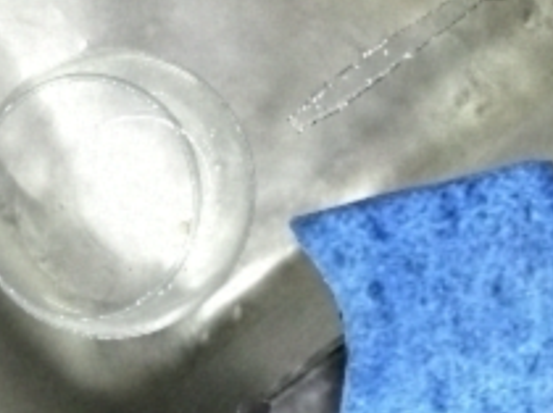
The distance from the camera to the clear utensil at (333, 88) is 32.0 centimetres.
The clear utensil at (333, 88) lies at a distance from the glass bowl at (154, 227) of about 10.9 centimetres.
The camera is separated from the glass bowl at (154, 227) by 33.1 centimetres.
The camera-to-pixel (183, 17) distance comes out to 33.1 centimetres.
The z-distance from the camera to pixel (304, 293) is 29.6 centimetres.
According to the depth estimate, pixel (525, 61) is 31.0 centimetres from the camera.
